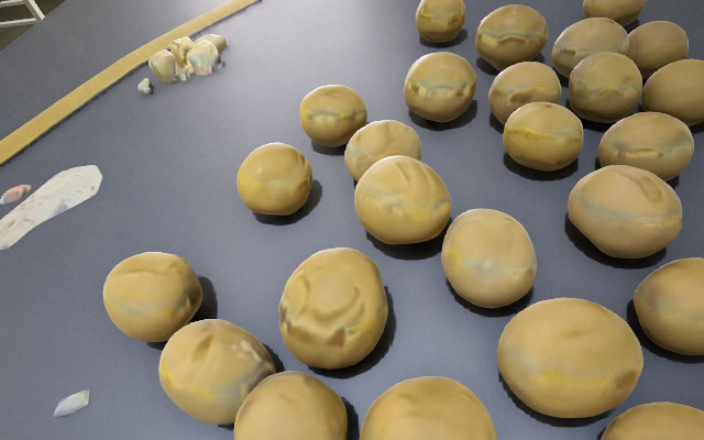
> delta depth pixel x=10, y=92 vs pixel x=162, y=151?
Around 8.6 centimetres
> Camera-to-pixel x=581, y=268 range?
Around 15.3 centimetres
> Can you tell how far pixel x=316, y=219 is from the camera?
Around 18.9 centimetres
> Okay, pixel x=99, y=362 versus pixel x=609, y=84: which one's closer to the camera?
Pixel x=99, y=362
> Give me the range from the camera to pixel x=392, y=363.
Around 14.0 centimetres
